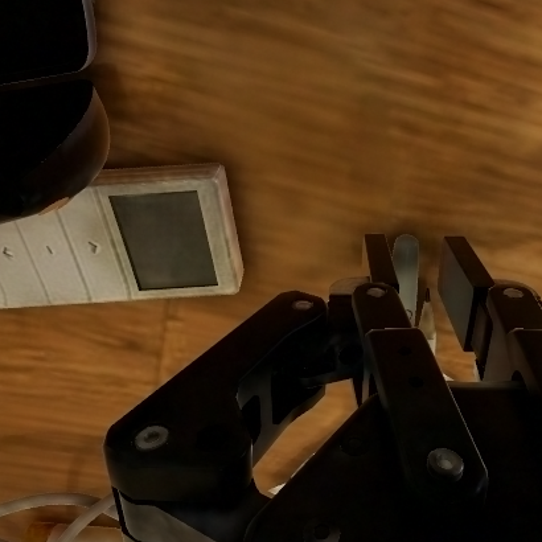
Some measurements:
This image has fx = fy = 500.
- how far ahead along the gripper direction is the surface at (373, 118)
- roughly 0.007 m
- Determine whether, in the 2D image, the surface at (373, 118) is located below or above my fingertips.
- above
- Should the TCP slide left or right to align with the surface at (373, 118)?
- left
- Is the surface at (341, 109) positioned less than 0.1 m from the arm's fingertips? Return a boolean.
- true
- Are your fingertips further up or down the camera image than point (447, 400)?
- up
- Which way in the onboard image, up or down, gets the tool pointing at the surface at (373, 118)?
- up
